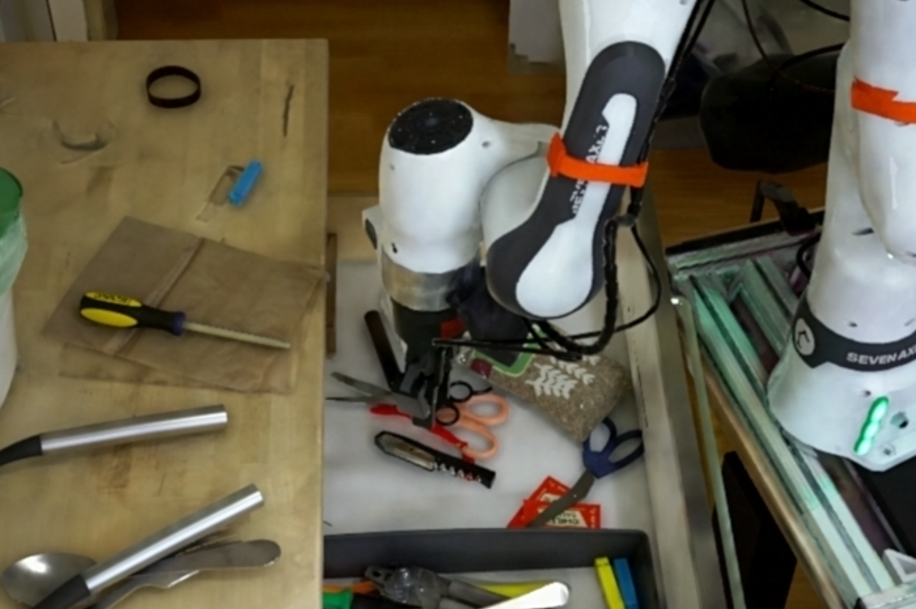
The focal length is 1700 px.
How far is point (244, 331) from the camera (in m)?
1.55
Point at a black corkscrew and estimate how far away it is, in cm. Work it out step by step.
Pixel: (432, 458)
Edges: (374, 436), (493, 483)
Apparent span = √((493 − 374)² + (483 − 436)²) = 128 px
Physical span ≈ 13.0 cm
Distance from the camera = focal length × physical span ÷ apparent span = 1700 × 13.0 ÷ 128 = 172.7 cm
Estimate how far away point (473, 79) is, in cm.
321.9
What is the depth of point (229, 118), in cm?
174.2
